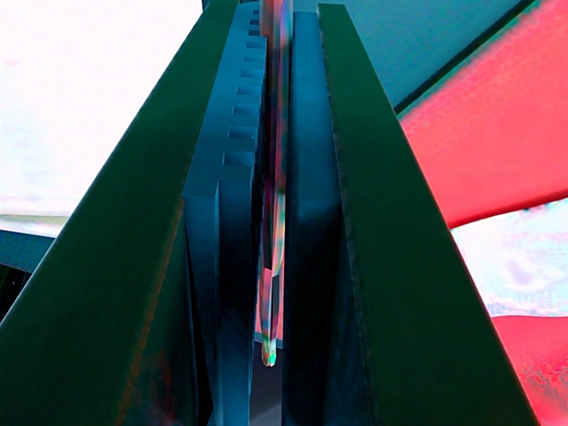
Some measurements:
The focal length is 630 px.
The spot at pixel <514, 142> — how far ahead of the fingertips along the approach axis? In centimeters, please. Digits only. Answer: 13.6
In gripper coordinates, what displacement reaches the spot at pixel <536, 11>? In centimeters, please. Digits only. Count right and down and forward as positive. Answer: [7.8, 2.1, 11.7]
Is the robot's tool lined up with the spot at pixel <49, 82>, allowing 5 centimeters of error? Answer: No.
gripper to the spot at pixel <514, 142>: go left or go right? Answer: right
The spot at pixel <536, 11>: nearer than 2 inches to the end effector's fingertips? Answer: No.
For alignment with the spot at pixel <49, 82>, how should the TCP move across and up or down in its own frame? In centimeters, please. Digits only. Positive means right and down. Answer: [-7.9, 4.5]
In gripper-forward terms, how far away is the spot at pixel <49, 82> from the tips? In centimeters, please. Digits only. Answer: 12.2
